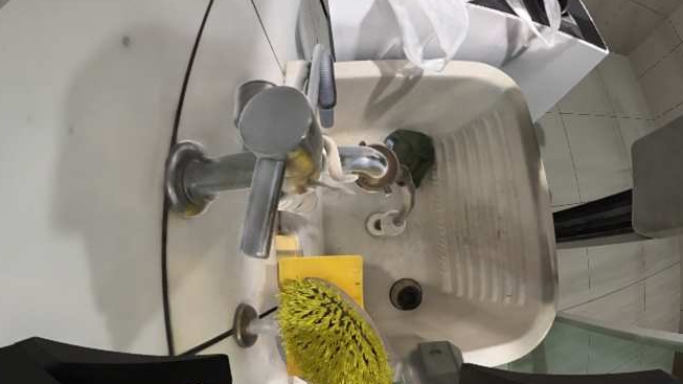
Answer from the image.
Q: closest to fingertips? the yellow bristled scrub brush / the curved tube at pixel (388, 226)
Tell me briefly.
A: The yellow bristled scrub brush sits closer.
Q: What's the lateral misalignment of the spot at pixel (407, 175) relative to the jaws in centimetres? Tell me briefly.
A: That's 3.6 centimetres right.
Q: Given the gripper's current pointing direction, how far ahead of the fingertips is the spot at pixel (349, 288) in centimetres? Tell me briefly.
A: The spot at pixel (349, 288): 14.6 centimetres.
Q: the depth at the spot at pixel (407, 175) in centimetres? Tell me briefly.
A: It's roughly 20.1 centimetres from the lens.
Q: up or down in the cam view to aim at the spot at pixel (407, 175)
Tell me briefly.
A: Up, toward the spot at pixel (407, 175).
